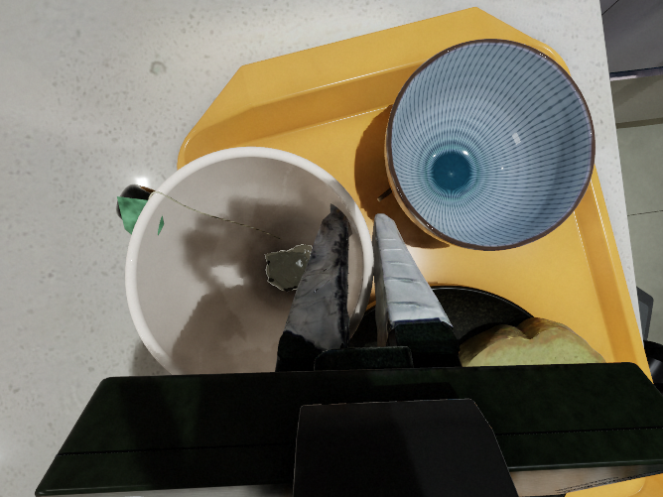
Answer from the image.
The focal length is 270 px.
<question>How far away does the blue striped bowl seen at (510, 167) sit from the point where this was shot?</question>
<answer>~18.5 centimeters</answer>
<question>What is the true 3D distance from the spot at pixel (287, 344) to the blue striped bowl seen at (510, 167)?</question>
<answer>~19.9 centimeters</answer>
<question>Is the spot at pixel (407, 255) at less than 20 centimeters from the camera? Answer yes or no.</question>
<answer>yes</answer>
